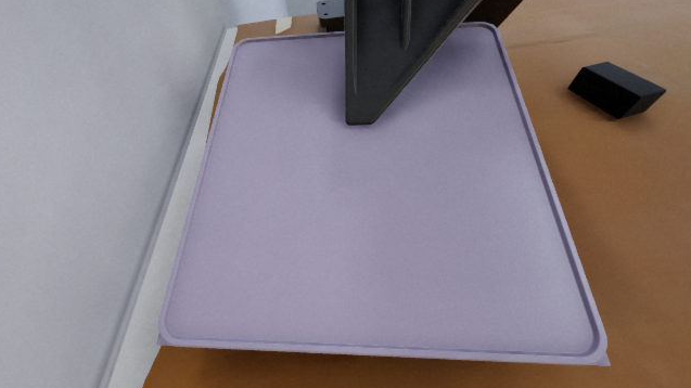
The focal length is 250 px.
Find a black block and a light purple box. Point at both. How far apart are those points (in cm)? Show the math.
Black block: at (613, 92), depth ≈ 19.5 cm
Light purple box: at (482, 211), depth ≈ 9.0 cm
Gap in the image plane ≈ 18.9 cm
Depth gap = 19.5 - 9.0 = 10.5 cm
Distance = √(gap in the image plane² + depth gap²) = √(18.9² + 10.5²) = 21.6 cm
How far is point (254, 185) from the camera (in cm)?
10.3
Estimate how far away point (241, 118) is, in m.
0.118
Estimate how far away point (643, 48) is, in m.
0.257
